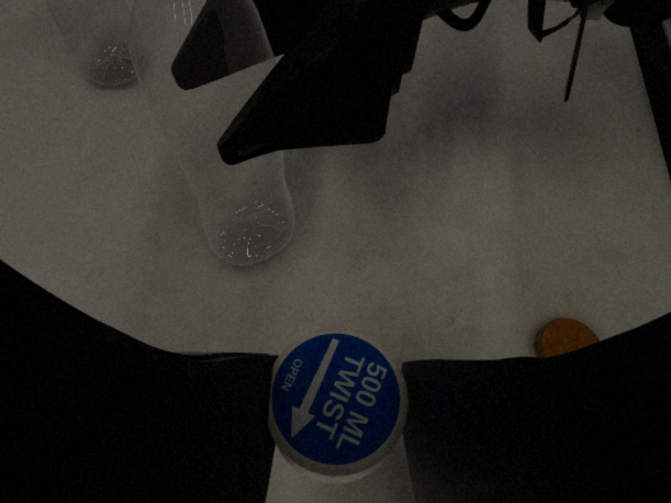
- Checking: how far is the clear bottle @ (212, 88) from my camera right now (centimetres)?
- 17.7 centimetres
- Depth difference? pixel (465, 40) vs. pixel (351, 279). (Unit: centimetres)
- 14.3 centimetres
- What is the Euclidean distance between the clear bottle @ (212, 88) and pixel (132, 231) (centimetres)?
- 19.9 centimetres
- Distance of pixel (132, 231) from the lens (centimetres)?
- 33.8 centimetres
